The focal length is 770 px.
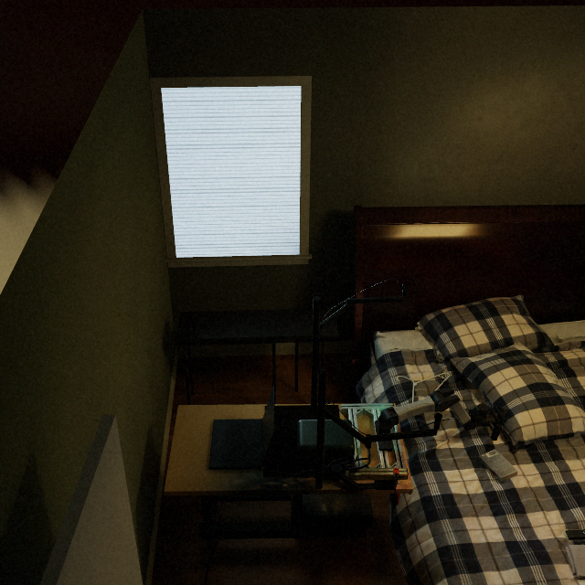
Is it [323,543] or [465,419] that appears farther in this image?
[323,543]

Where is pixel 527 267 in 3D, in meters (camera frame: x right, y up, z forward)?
(1.477, 0.158, 4.802)

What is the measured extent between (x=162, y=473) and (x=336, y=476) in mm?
1371

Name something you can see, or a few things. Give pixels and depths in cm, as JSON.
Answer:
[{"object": "dark flat panel", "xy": [252, 434], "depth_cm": 382.5}, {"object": "checkered pillow", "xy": [528, 401], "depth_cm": 399.5}, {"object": "book", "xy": [496, 464], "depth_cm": 377.6}]

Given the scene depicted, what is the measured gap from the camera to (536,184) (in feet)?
16.370

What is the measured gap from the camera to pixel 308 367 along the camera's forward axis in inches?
215.61

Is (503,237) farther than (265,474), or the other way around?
(503,237)

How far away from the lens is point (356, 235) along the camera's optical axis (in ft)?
15.360

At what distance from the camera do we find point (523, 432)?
3894mm

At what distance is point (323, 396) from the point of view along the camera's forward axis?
3247 mm

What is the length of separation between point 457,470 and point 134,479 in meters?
1.566

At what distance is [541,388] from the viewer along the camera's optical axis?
13.363ft

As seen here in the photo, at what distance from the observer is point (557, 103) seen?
185.17 inches

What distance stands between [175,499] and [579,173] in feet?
10.681

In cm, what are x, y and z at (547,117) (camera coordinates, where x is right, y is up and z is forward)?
(157.9, 108.6, 474.7)

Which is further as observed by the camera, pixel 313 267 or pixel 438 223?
pixel 313 267

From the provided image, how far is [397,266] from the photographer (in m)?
4.756

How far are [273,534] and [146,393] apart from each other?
3.327 feet
